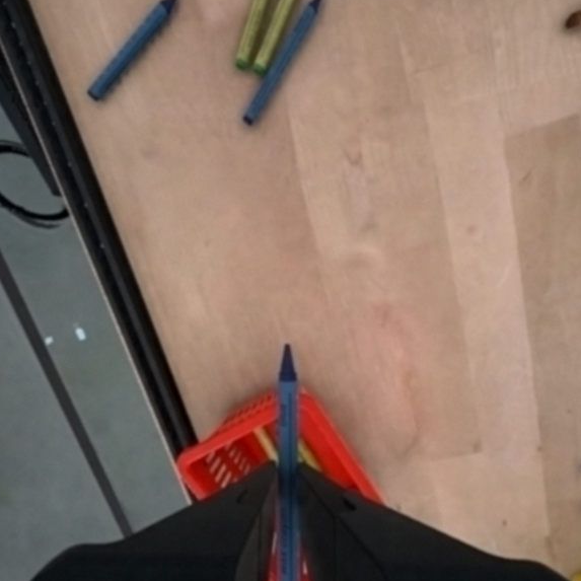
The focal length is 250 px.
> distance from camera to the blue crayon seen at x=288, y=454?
95 millimeters
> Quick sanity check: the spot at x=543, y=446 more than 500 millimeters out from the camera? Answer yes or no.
no
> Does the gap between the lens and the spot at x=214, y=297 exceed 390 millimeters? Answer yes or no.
no
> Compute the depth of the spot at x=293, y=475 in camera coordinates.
95 millimeters
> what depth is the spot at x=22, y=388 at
1178 millimeters
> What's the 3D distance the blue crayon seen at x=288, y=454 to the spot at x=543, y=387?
249 millimeters
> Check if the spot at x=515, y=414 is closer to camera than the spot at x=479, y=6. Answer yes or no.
no
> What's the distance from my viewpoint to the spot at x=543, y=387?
227 millimeters
